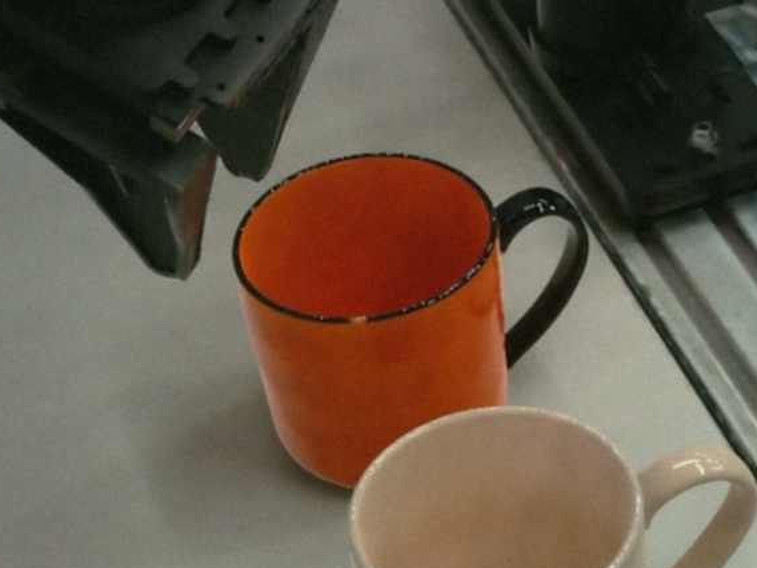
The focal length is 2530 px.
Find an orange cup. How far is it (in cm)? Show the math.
Location: (357, 296)
Edges: (258, 366), (566, 198)
Span in the image = sqrt((566 - 258)^2 + (366 - 198)^2) = 351 px
Actual span: about 12.0 cm
Distance from the camera = focal length * actual span / span in the image = 2530 * 12.0 / 351 = 86.5 cm
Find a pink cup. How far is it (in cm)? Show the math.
Location: (569, 518)
Edges: (346, 523), (753, 523)
Span in the image = 753 - 346 = 407 px
Actual span: about 12.9 cm
Distance from the camera = focal length * actual span / span in the image = 2530 * 12.9 / 407 = 80.2 cm
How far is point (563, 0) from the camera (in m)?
0.991
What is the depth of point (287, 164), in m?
1.026
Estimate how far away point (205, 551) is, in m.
0.873
